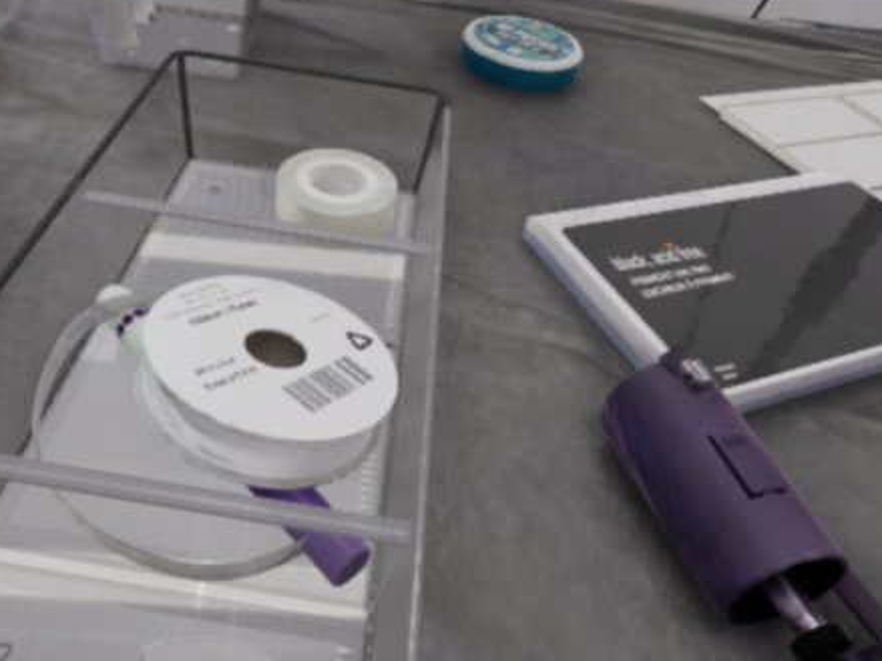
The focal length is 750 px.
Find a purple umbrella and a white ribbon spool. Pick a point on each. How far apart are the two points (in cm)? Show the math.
Purple umbrella: pixel (738, 485), depth ≈ 20.9 cm
White ribbon spool: pixel (272, 376), depth ≈ 22.4 cm
Offset across the image ≈ 13.6 cm
Depth offset = 22.4 - 20.9 = 1.5 cm
Straight-line distance = √(offset across the image² + depth offset²) = √(13.6² + 1.5²) = 13.7 cm
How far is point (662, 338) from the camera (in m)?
0.286
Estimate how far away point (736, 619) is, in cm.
21.3
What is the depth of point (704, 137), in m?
0.454
